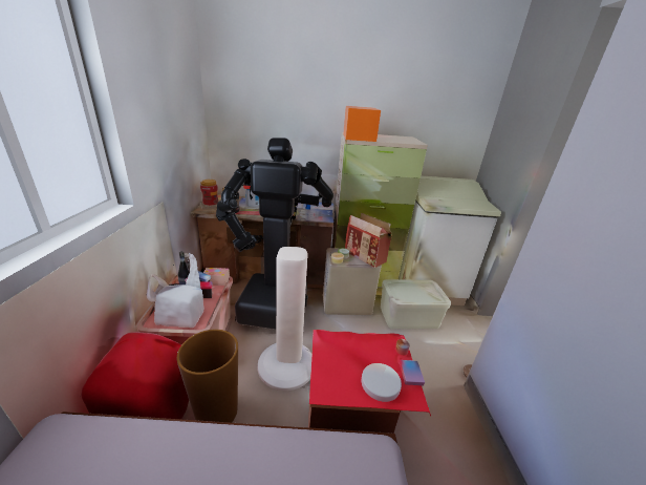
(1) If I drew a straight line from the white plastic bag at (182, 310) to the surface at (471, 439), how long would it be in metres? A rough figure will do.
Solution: Around 1.7m
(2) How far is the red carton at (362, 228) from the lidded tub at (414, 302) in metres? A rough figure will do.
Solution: Around 0.7m
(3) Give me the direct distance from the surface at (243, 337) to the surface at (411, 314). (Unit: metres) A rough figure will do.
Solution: Around 1.3m
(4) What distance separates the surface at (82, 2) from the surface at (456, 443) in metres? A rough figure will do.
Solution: Around 2.7m
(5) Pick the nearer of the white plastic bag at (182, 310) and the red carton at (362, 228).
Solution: The white plastic bag
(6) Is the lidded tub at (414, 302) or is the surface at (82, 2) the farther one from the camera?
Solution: The lidded tub at (414, 302)
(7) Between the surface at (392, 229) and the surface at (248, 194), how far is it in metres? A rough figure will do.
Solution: Around 1.3m
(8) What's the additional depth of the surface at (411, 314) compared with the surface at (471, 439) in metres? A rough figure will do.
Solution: Around 0.7m
